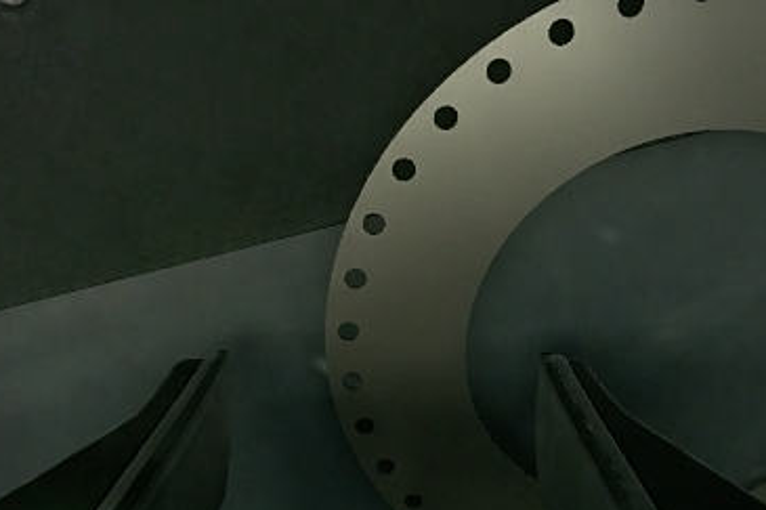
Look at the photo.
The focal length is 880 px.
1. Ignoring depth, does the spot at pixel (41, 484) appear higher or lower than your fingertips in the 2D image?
Lower
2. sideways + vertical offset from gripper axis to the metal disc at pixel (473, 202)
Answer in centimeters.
1.5 cm to the right, 4.2 cm up
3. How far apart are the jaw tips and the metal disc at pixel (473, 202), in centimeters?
4.5 cm
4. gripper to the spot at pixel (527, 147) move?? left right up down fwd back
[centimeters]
2.4 cm to the right, 5.2 cm up, 0.5 cm forward
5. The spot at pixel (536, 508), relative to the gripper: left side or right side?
Right
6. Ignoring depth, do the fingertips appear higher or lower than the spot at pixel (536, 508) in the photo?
Higher
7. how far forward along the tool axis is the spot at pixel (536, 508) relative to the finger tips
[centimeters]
1.8 cm
